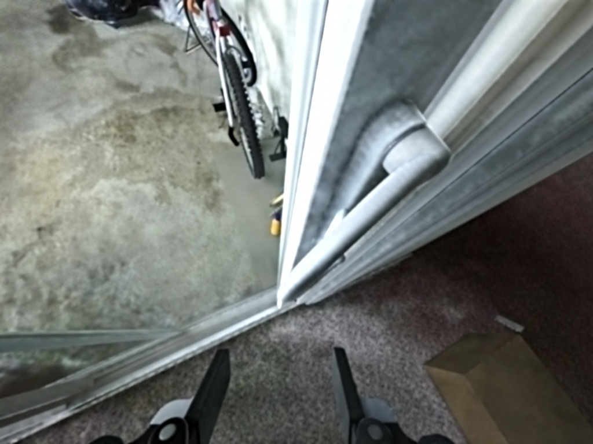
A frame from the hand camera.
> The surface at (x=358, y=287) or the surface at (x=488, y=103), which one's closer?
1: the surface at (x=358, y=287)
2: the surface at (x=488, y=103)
2
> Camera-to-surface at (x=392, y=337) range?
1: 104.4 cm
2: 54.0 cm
1
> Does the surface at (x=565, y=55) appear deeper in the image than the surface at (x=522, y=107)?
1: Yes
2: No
2
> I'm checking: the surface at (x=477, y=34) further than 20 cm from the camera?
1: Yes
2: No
2
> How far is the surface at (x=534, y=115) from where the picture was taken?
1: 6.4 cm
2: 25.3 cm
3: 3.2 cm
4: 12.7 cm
4
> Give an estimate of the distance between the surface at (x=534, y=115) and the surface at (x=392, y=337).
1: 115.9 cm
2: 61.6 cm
1
